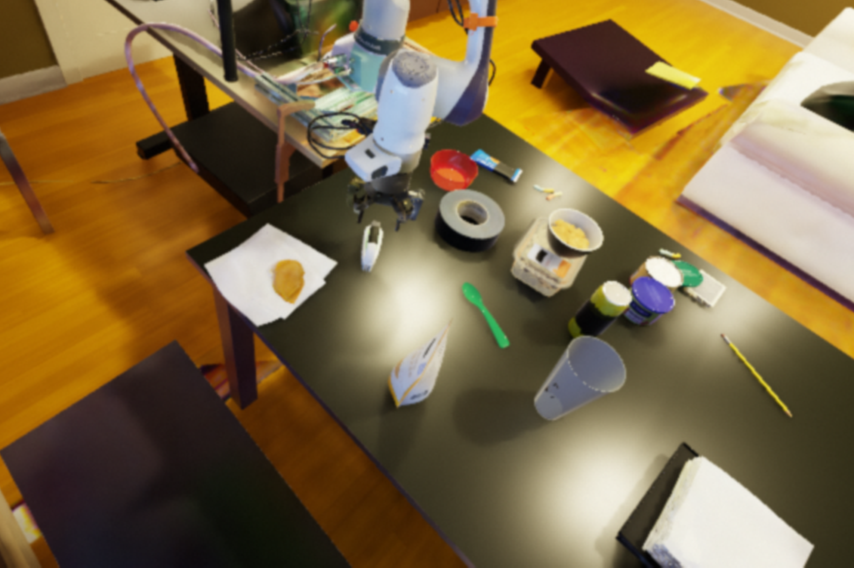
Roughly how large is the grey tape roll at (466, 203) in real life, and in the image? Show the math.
Actual size ≈ 14.7 cm
Opposite edges: (439, 206), (498, 235)
Size in pixels = √((498 - 439)² + (235 - 206)²) = 66 px
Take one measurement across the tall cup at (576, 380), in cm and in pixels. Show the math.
Actual size ≈ 8.8 cm
Opposite edges: (564, 354), (588, 403)
Size in pixels = √((588 - 564)² + (403 - 354)²) = 55 px
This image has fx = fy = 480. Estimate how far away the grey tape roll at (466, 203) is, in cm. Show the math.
Depth = focal length · actual size / size in pixels = 480 · 14.7 / 66 = 106.9 cm
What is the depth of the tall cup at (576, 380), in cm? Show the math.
Depth = focal length · actual size / size in pixels = 480 · 8.8 / 55 = 76.8 cm
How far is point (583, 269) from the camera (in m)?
1.110
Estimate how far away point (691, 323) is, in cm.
106.4
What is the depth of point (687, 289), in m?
1.114
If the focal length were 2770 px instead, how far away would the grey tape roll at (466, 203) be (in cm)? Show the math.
Depth = focal length · actual size / size in pixels = 2770 · 14.7 / 66 = 617.0 cm
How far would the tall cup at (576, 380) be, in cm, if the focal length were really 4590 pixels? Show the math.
Depth = focal length · actual size / size in pixels = 4590 · 8.8 / 55 = 734.4 cm
